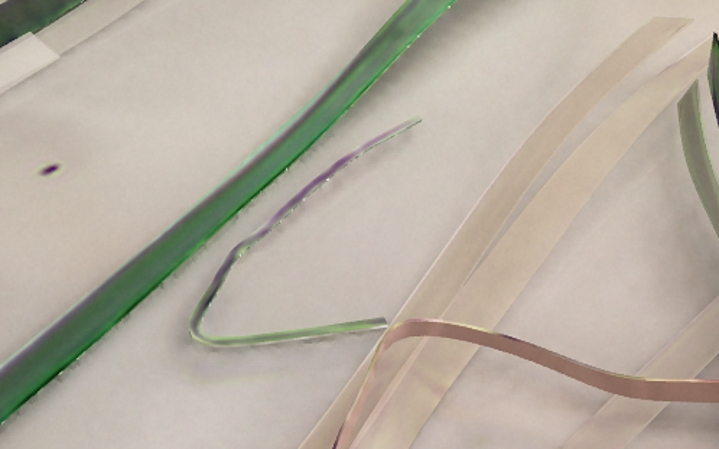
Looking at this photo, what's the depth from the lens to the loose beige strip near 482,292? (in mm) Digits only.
364
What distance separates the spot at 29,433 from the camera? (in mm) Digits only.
342
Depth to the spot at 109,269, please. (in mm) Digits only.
377
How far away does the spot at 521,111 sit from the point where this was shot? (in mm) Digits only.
418
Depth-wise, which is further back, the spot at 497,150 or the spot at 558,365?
spot at 497,150
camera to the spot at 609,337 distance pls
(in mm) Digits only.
362
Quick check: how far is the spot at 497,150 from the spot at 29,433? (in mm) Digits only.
120
